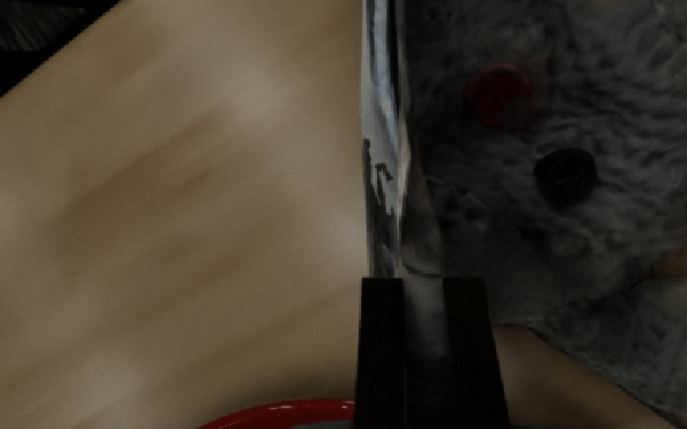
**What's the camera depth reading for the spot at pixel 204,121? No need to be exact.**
0.27 metres.

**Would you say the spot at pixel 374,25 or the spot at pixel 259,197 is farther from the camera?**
The spot at pixel 259,197.

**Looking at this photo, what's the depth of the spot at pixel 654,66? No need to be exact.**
0.20 metres.

